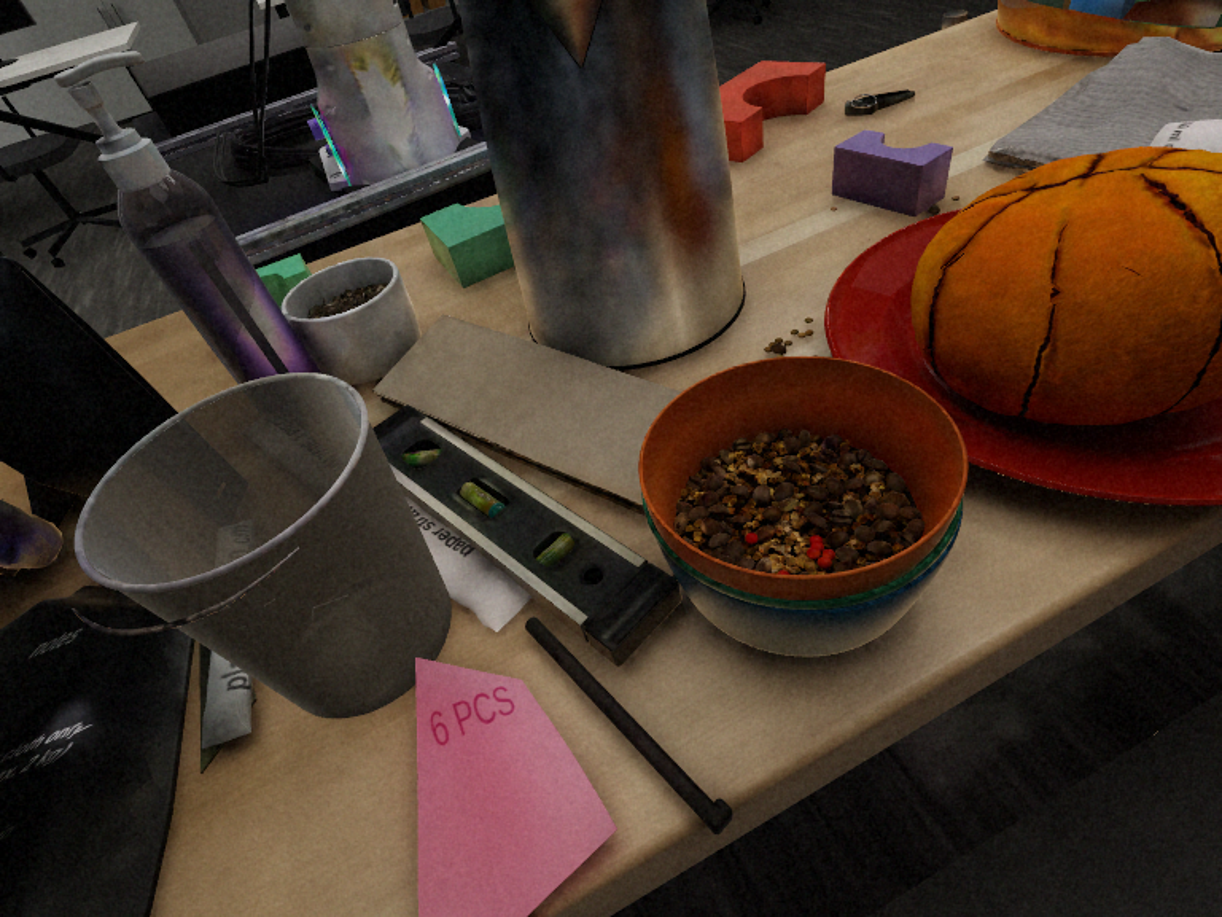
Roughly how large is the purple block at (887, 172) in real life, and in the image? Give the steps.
Real size ~ 8.3 cm
Opposite edges: (834, 162), (946, 184)
Apparent size = sqrt((946 - 834)**2 + (184 - 162)**2) = 114 px
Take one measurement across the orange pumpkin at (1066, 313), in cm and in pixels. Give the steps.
Real size ~ 12.3 cm
Opposite edges: (1066, 158), (1066, 425)
Apparent size = 425 - 158 = 267 px
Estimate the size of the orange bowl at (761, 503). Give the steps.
Real size ~ 12.0 cm
Opposite edges: (639, 478), (967, 478)
Apparent size = 967 - 639 = 328 px
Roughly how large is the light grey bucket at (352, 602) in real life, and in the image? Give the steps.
Real size ~ 12.9 cm
Opposite edges: (177, 414), (310, 712)
Apparent size = sqrt((310 - 177)**2 + (712 - 414)**2) = 326 px
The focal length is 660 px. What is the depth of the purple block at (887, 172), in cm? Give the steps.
Depth = focal length * real size / apparent size = 660 * 8.3 / 114 = 48.1 cm
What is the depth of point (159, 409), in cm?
34.2
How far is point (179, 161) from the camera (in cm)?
107.7
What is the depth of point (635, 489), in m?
0.328
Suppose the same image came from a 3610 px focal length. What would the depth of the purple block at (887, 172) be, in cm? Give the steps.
Depth = focal length * real size / apparent size = 3610 * 8.3 / 114 = 262.8 cm
